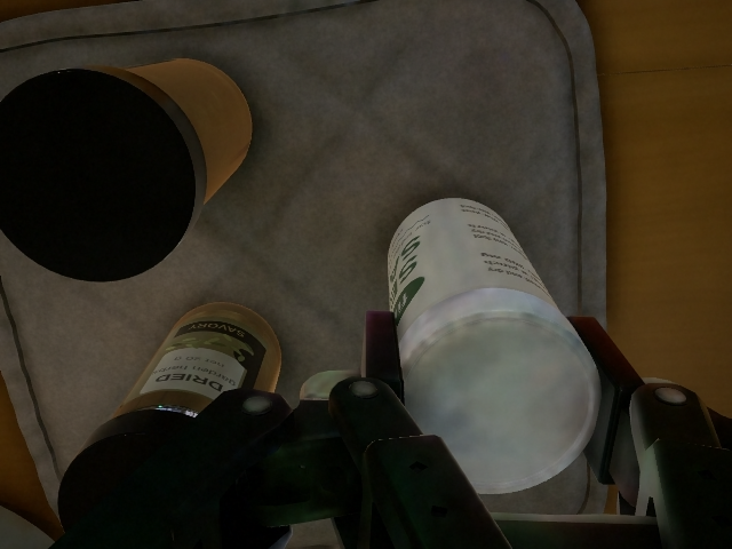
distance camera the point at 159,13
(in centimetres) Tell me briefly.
Depth: 21.9 cm.

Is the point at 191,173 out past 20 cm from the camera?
no

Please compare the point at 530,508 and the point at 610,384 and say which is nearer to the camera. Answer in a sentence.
The point at 610,384 is in front.

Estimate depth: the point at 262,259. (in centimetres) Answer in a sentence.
The depth is 24.2 cm.

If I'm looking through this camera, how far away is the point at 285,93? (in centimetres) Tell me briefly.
Around 22.4 cm.

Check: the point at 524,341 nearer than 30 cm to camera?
yes

